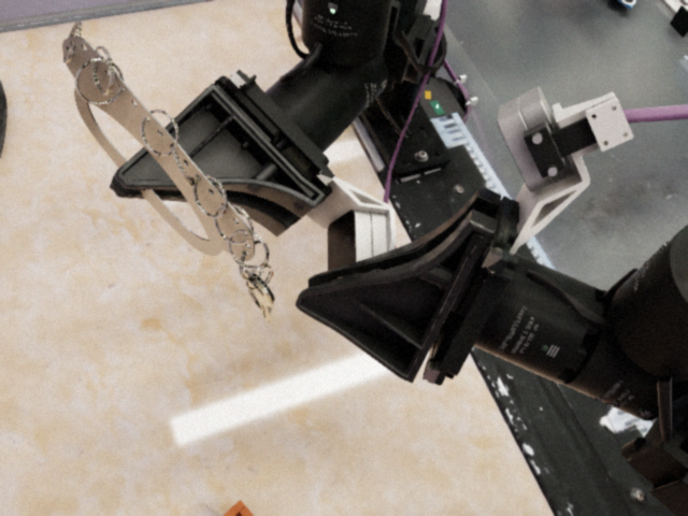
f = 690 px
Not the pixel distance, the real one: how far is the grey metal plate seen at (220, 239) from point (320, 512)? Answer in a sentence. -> A string stretched from the grey metal plate seen at (220, 239) to point (320, 512) would measure 288 millimeters.
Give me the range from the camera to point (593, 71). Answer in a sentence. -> The scene depth at point (593, 71) is 896 millimeters.
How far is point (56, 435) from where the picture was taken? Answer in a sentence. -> Looking through the camera, point (56, 435) is about 573 millimeters away.
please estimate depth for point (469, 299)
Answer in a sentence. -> Relative to the camera, point (469, 299) sits at a depth of 348 millimeters.
